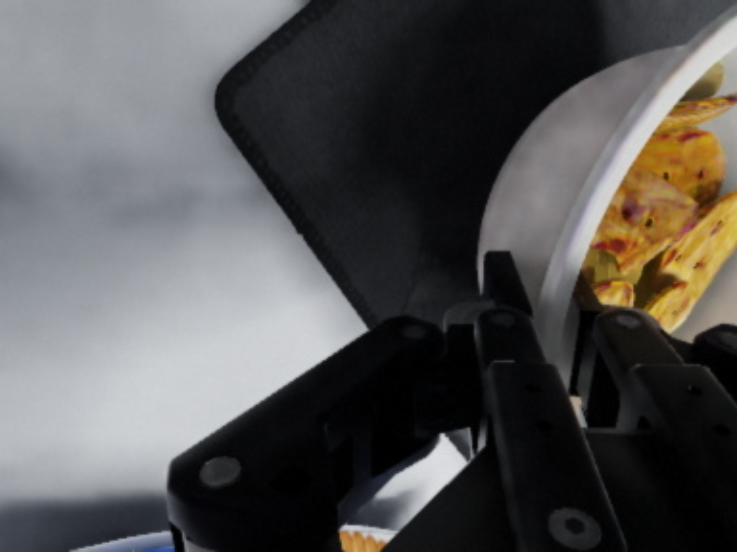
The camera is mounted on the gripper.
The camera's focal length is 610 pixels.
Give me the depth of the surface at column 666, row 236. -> 19.2 cm from the camera.
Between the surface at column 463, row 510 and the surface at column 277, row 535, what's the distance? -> About 2.4 cm apart.
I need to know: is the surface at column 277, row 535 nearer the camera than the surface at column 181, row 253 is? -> yes
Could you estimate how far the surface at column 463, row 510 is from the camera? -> Approximately 7.9 cm.
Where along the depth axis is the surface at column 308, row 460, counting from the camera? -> It's about 8.5 cm away.
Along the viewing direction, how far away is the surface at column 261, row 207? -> Approximately 16.0 cm.
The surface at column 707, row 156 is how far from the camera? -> Roughly 20.1 cm.
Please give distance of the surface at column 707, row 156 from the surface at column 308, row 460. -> approx 18.2 cm
